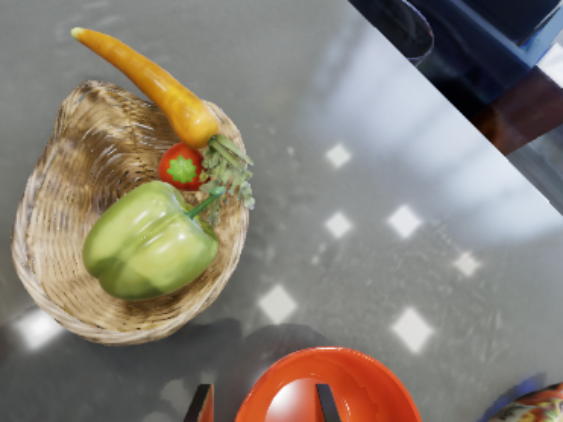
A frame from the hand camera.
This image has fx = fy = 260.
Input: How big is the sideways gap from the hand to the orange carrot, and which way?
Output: left by 5.6 centimeters
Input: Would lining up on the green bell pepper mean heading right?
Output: no
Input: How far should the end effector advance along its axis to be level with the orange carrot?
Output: 9.2 centimeters
